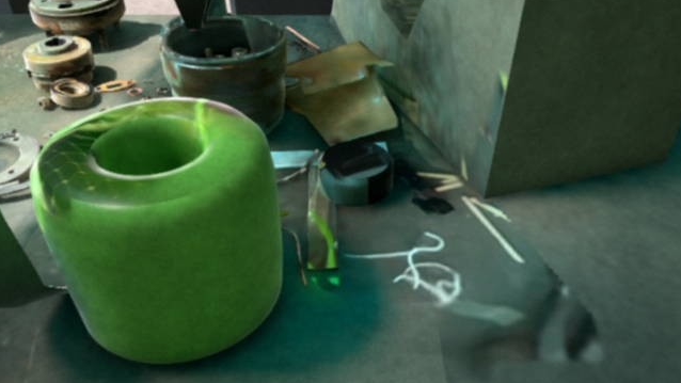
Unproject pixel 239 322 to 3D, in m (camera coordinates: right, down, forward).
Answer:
(-0.052, 0.068, 0.298)

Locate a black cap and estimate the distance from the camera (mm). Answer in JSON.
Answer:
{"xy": [338, 181], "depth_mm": 394}

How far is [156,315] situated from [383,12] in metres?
0.344

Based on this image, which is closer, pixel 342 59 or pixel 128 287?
pixel 128 287

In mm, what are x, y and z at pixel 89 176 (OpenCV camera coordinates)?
(-109, -6, 252)

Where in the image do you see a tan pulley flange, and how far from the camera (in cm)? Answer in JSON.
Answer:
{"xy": [63, 59], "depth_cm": 51.9}

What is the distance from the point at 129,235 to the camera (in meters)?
0.242

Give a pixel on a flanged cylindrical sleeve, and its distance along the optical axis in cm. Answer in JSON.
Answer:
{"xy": [68, 16], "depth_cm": 57.7}

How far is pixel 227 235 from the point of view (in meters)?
0.261

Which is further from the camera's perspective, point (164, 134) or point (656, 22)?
point (656, 22)

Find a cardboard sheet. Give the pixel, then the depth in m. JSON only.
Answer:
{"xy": [330, 102], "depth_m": 0.496}

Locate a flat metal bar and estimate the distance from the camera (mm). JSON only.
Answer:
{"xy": [321, 250], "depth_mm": 366}

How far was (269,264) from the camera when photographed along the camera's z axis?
0.301 m

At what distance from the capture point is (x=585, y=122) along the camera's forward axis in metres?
0.403

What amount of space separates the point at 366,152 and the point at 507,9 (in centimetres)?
13.2

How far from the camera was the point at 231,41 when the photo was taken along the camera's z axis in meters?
0.502

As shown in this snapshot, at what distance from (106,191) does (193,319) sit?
0.075m

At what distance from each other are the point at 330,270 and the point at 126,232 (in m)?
0.143

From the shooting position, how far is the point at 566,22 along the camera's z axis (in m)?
0.352

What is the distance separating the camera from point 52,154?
0.268 metres

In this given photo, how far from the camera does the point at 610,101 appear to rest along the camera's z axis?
1.311 feet

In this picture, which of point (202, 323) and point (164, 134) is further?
point (164, 134)
